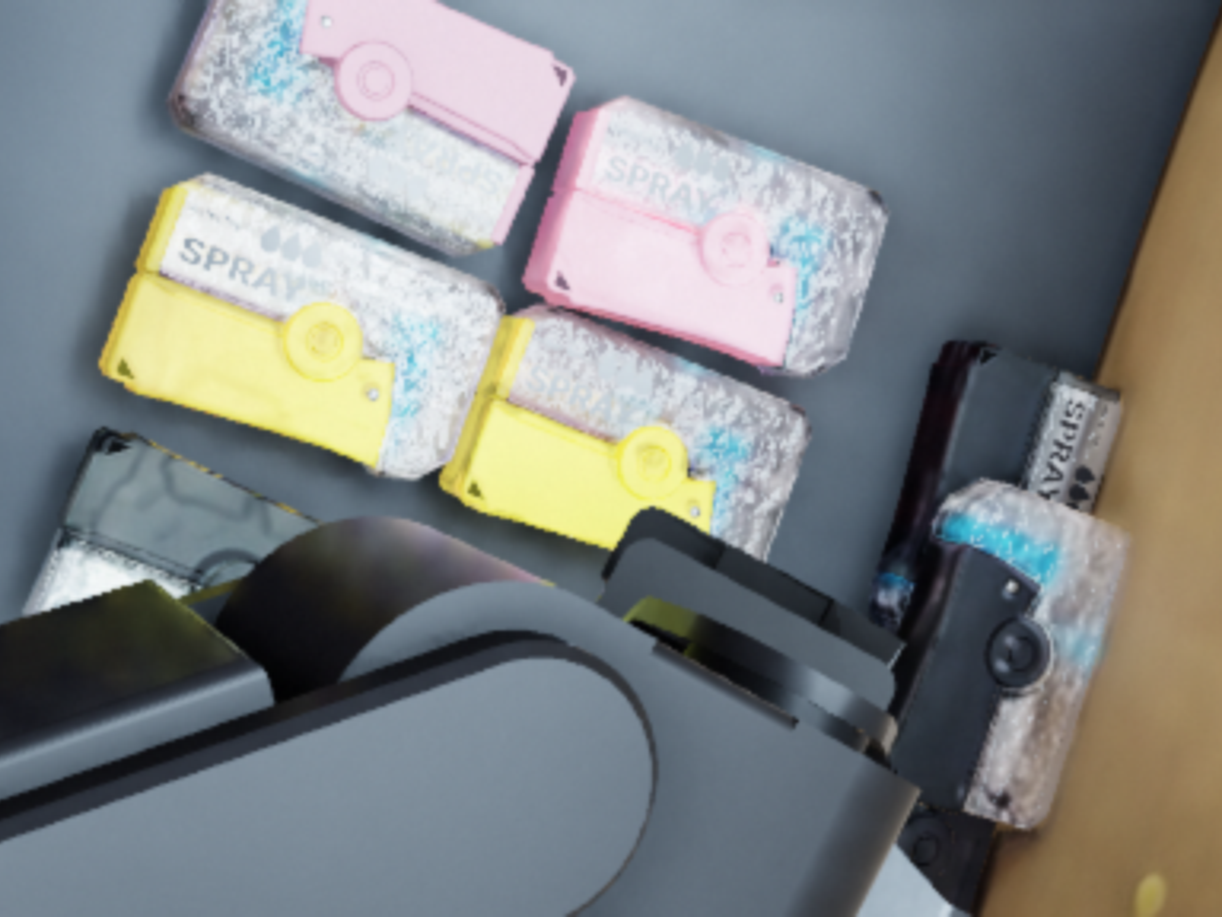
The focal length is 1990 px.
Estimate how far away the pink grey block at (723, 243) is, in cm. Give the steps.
Actual span ≈ 9.2 cm
Endpoints: (554, 188), (864, 290)
Span in pixels = √((864 − 554)² + (290 − 188)²) = 326 px
Distance from the camera = focal length × actual span ÷ span in pixels = 1990 × 9.2 ÷ 326 = 56.2 cm
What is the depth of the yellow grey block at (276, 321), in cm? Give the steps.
Actual span ≈ 9.1 cm
Endpoints: (137, 269), (473, 395)
Span in pixels = √((473 − 137)² + (395 − 269)²) = 359 px
Distance from the camera = focal length × actual span ÷ span in pixels = 1990 × 9.1 ÷ 359 = 50.4 cm
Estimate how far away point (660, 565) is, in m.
0.423
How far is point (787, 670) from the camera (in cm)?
32.3
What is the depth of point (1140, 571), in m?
0.557
